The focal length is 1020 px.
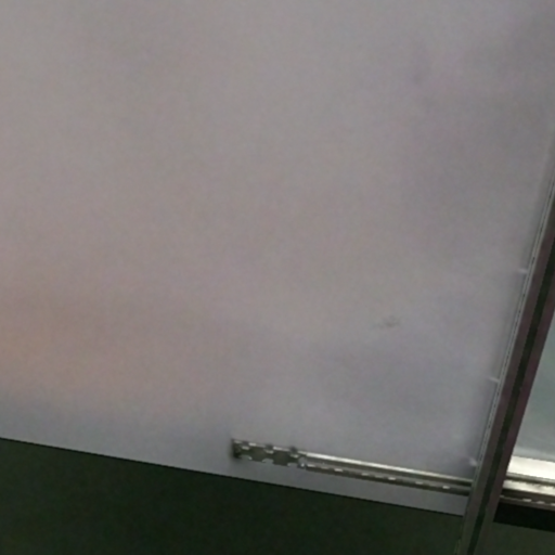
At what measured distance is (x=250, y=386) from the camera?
1.178 metres

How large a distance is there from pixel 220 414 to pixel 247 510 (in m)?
0.911

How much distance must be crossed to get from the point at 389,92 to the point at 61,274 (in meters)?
0.430

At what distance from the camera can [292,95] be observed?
910 mm

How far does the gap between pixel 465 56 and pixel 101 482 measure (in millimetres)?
1493

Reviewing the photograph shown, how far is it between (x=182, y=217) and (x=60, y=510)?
1.212 meters

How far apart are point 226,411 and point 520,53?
570 millimetres

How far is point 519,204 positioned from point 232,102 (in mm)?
280

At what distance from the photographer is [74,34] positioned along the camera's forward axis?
90.8 cm

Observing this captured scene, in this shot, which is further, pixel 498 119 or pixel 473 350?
pixel 473 350

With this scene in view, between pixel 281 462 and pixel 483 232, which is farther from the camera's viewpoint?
pixel 281 462

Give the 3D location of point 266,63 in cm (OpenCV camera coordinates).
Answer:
(-1.0, -18.8, 89.3)

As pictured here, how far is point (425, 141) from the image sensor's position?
917mm

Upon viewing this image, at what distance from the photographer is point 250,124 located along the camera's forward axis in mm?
938

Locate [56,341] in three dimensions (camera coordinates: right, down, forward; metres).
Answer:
(-0.256, 0.075, 1.187)

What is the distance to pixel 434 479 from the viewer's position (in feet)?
4.017

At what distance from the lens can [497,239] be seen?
0.976 m

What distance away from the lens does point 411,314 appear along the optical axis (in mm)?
1060

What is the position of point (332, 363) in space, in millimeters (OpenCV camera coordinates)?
(60, 95, 1129)

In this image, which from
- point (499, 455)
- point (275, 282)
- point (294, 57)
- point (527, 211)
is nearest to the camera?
point (294, 57)

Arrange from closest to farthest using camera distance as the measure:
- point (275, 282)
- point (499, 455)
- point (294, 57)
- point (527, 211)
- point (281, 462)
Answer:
point (294, 57) → point (527, 211) → point (275, 282) → point (499, 455) → point (281, 462)

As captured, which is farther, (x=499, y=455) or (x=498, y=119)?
(x=499, y=455)

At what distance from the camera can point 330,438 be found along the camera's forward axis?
121.4 cm
